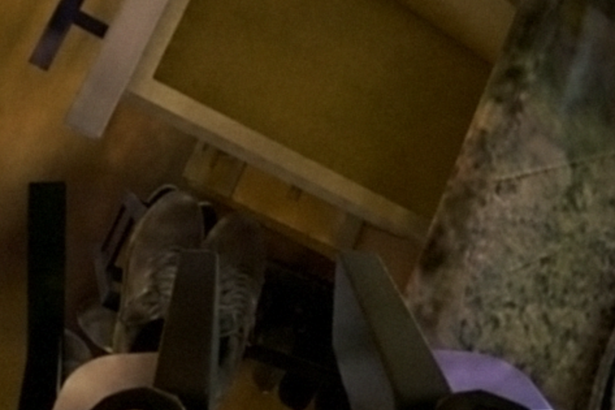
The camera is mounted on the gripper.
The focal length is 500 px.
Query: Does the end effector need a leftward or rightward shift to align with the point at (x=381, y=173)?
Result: right
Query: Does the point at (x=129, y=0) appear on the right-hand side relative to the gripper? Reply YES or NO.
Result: NO
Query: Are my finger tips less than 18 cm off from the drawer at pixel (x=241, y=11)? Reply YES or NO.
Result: NO
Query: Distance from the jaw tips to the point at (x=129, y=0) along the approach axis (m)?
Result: 0.166 m
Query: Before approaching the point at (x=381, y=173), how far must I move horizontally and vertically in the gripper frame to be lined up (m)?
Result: 0.106 m to the right and 0.074 m down
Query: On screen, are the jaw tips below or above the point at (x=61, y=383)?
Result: above
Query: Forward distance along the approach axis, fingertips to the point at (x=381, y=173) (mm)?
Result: 293 mm
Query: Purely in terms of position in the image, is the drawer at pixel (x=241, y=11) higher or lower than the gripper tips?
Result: higher
